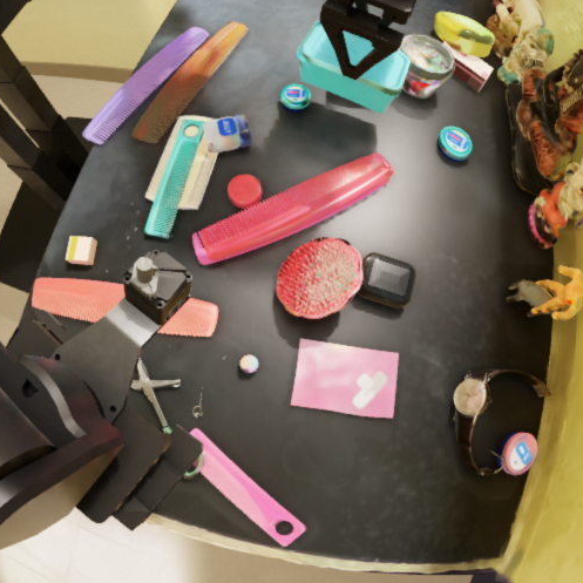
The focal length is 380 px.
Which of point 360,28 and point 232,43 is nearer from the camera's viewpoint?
point 360,28

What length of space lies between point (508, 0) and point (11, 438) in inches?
28.87

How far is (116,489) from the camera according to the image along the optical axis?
160 mm

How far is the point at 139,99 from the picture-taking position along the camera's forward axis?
1.306 ft

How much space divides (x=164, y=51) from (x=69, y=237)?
285 millimetres

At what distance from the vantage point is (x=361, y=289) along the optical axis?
35.2 cm

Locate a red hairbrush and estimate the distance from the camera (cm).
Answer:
[303, 278], 35.0 cm

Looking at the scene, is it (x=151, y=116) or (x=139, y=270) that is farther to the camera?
(x=151, y=116)

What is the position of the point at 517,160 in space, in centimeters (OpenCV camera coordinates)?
(29.2, -14.9, 40.5)

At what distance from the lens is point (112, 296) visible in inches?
13.63

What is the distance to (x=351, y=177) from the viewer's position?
1.265 feet

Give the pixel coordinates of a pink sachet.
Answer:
(344, 386)

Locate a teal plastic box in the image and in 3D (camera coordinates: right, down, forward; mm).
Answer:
(361, 95), at (75, -189, 339)

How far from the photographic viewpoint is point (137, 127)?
0.387 m

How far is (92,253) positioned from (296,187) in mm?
222

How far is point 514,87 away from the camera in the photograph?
0.434 m

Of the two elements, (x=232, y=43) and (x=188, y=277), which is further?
(x=232, y=43)

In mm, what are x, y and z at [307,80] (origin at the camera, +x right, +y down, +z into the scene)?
(23, -214, 349)

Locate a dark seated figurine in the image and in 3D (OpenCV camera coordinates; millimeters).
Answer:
[534, 144], at (305, -161, 380)

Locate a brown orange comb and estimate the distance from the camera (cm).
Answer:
[212,58], 41.8 cm

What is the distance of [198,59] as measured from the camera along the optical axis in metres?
0.415

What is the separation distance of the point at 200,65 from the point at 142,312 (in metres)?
0.381

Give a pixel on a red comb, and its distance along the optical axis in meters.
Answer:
[317, 204], 0.374 meters
